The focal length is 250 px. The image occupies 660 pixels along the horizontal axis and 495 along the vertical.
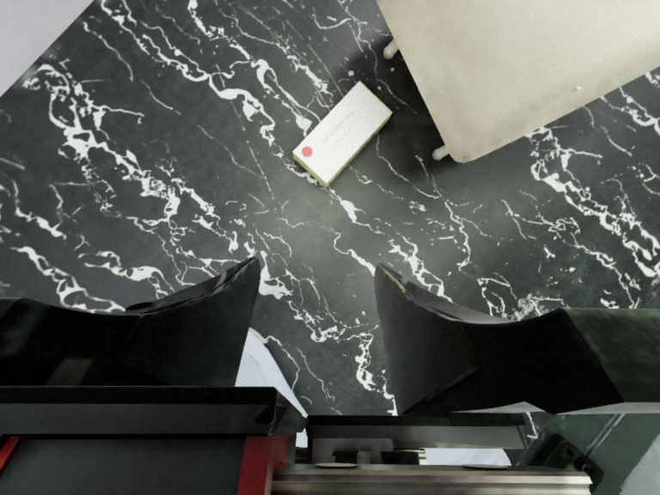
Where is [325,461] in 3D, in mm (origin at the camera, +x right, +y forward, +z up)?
(-1, 64, -55)

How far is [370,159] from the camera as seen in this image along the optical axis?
0.939 ft

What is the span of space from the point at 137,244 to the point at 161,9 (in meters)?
0.258

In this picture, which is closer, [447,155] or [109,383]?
[109,383]

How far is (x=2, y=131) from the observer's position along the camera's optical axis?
0.859 feet

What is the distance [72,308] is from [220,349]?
285mm

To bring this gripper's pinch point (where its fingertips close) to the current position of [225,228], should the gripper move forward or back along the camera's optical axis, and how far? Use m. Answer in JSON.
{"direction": "forward", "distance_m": 0.131}

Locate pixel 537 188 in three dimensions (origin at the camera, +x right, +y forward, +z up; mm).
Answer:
(248, 299, 70)

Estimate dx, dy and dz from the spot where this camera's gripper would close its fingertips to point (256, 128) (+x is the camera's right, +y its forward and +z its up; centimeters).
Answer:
(-7.4, 13.4, 13.8)

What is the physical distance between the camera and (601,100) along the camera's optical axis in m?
0.304

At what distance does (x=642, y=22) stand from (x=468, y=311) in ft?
0.415

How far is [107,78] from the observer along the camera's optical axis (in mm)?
269

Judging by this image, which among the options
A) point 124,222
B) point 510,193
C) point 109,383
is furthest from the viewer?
point 510,193

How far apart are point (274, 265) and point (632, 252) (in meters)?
0.434

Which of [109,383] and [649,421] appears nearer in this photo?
[109,383]

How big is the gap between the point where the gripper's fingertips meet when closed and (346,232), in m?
0.144

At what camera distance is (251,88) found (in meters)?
0.278

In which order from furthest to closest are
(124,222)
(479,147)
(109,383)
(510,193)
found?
(510,193) → (124,222) → (479,147) → (109,383)

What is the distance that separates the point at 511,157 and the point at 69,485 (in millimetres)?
386

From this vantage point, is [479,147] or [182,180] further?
[182,180]

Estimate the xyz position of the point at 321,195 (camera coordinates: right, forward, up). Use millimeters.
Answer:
(-9, 283, 59)

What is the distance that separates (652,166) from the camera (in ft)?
1.011

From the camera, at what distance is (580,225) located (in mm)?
302

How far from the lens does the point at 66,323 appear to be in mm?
42

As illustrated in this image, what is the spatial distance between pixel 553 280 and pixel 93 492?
40.1 cm

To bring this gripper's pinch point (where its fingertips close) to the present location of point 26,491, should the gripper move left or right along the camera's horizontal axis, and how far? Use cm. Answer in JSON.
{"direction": "left", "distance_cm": 2.2}

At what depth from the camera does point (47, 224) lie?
26.4 cm
